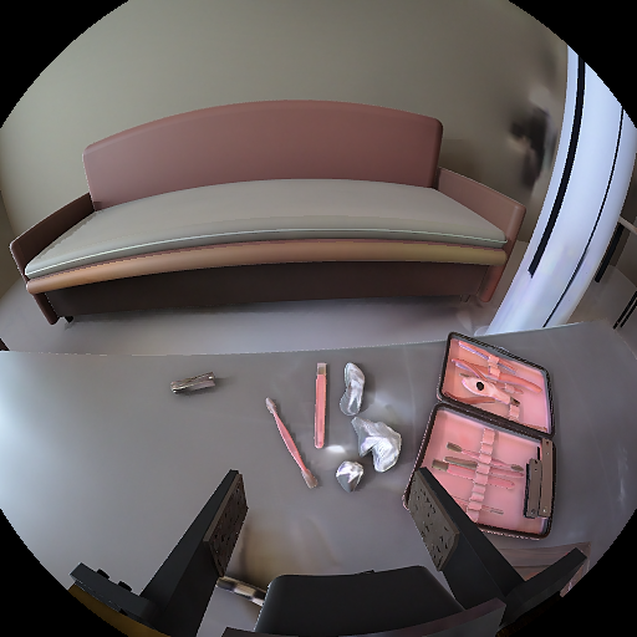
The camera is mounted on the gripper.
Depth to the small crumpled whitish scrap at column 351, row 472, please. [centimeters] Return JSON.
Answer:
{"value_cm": 16.1}
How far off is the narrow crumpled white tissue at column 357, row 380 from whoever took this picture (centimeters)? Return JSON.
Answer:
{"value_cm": 22.5}
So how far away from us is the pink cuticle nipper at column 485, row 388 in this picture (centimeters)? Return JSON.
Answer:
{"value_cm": 21.2}
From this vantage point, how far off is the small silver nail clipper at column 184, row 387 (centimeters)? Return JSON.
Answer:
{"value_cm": 20.7}
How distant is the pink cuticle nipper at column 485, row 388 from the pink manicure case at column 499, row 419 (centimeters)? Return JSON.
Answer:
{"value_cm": 3.7}
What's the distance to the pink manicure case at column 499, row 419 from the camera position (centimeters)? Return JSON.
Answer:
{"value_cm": 18.3}
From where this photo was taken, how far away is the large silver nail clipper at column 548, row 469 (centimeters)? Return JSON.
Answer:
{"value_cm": 13.4}
